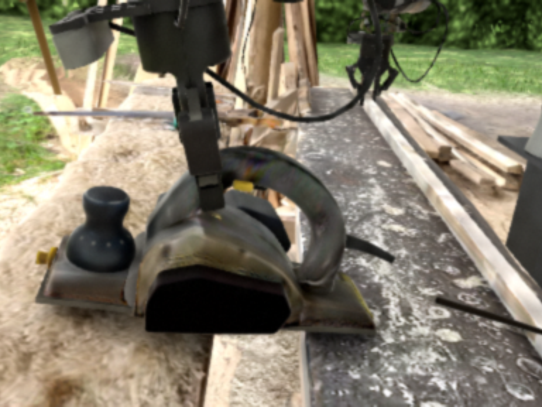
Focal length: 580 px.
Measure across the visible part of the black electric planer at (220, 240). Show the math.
Real size ~ 28.2 cm
Edges: (62, 240), (362, 240)
Size in pixels = 362 - 62 = 300 px
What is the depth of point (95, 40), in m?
0.43
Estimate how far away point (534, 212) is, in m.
1.23
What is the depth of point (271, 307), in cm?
49.7
